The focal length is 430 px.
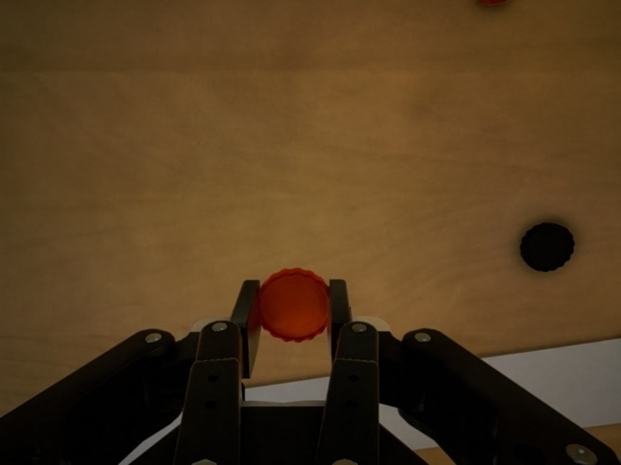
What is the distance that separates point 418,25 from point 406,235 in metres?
0.120

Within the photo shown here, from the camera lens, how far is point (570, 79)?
239 millimetres

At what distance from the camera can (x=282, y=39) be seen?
0.763 feet

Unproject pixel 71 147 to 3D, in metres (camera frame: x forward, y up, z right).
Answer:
(0.249, 0.050, -0.140)

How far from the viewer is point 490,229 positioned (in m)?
0.265

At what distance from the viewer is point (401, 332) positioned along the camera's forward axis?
286 mm

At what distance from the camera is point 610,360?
29.1cm

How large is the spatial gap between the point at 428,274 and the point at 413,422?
0.522 ft

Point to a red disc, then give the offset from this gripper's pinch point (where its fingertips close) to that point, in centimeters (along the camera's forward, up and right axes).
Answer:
[282, 304], offset (-0.4, -0.1, -0.5)

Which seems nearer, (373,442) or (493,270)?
(373,442)

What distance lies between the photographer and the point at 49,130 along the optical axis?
246 millimetres

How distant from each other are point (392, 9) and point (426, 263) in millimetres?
149

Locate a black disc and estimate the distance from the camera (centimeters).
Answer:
[542, 239], 26.2 centimeters

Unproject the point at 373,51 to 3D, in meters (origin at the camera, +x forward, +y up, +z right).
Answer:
(0.235, 0.100, 0.035)

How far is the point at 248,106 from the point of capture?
243 mm

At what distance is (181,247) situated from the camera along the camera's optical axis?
268 mm

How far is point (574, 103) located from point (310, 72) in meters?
0.152

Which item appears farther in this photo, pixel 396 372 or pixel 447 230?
pixel 447 230
